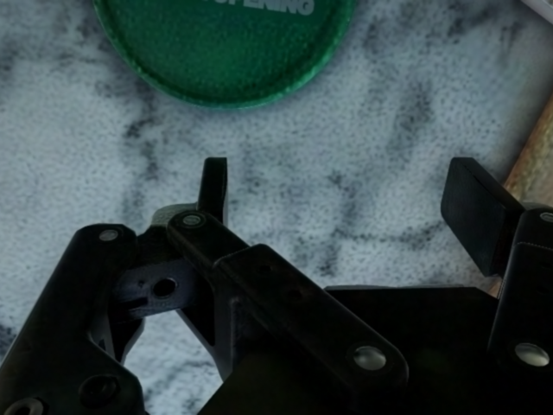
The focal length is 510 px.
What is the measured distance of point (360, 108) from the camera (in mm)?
187

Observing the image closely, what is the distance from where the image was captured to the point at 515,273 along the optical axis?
97 millimetres

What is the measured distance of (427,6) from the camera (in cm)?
17.4

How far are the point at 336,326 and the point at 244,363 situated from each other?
0.017 meters

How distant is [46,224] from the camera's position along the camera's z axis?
0.196 meters

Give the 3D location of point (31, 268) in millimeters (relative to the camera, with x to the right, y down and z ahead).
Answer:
(-99, 25, 203)

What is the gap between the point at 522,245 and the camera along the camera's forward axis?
0.106m

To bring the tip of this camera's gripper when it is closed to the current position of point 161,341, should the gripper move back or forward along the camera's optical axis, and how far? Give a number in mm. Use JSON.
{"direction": "forward", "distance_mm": 48}

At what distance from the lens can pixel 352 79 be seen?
0.182 meters

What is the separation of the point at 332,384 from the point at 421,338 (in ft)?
0.074

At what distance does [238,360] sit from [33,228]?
0.127 m

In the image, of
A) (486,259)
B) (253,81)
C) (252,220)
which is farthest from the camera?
(252,220)

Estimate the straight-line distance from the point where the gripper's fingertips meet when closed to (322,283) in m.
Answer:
0.061

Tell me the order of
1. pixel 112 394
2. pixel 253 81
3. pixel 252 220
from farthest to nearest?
1. pixel 252 220
2. pixel 253 81
3. pixel 112 394

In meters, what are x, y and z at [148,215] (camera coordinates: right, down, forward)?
(-0.050, 0.003, 0.197)

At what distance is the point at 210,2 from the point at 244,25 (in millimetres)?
13

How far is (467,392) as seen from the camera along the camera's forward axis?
80 millimetres

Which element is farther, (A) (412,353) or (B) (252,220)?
(B) (252,220)

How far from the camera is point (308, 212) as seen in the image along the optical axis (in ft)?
0.663

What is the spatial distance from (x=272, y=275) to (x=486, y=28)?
0.136m

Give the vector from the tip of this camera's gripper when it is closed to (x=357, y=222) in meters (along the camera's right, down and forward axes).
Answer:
(0.013, 0.018, 0.032)

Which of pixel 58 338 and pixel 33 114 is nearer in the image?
pixel 58 338

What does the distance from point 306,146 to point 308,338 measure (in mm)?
120

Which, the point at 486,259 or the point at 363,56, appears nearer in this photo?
the point at 486,259

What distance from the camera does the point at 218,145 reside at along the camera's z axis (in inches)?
7.41

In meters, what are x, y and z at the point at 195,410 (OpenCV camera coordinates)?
(-0.038, 0.096, 0.239)

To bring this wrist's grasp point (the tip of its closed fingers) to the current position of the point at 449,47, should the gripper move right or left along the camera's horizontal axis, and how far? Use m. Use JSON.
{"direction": "right", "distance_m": 0.042}
